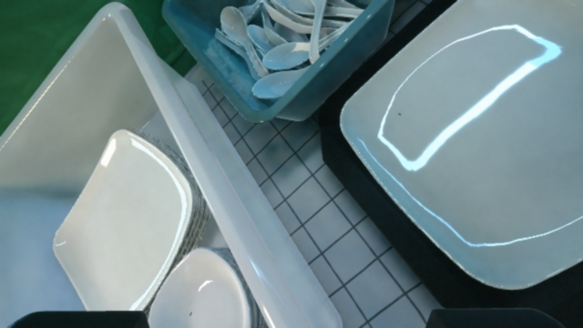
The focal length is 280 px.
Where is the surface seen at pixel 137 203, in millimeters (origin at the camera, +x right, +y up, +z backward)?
(-228, -59, -411)

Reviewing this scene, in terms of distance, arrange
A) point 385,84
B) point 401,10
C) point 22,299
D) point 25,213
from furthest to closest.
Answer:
point 25,213, point 22,299, point 401,10, point 385,84

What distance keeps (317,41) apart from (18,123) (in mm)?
443

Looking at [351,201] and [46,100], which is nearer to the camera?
[351,201]

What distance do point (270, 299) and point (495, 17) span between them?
338mm

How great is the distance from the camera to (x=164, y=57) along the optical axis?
20.21 inches

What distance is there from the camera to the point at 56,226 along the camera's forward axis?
0.486 metres

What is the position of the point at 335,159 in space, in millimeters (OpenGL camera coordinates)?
(49, 5, -306)

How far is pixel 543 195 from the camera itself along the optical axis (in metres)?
0.236

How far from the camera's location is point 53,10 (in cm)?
38.4

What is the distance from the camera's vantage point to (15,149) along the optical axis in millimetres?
425

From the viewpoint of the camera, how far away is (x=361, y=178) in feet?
0.945

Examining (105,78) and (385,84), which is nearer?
(385,84)

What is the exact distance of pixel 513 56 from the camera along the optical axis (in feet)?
0.885

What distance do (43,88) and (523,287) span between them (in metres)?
0.591

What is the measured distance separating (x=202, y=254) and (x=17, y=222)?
1.221 ft

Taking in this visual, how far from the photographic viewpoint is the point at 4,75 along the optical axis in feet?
1.331

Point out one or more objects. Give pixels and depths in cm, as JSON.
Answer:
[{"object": "white spoon", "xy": [236, 29], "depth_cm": 43.9}]
